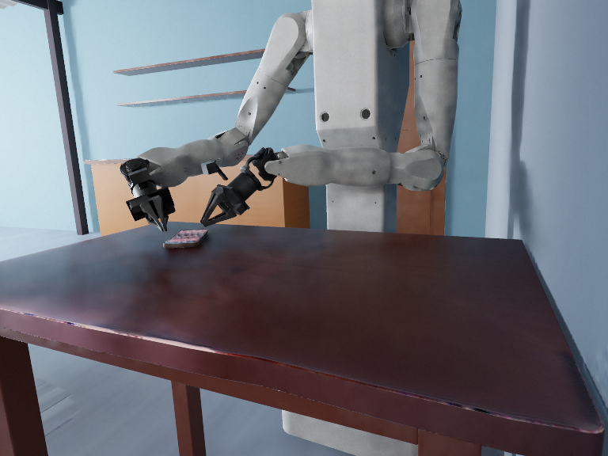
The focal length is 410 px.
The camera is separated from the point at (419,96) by 1.098 m.
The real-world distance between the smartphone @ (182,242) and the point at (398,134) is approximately 0.761 m.
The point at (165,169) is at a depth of 1.089 m.
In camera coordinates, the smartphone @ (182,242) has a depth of 0.917 m.
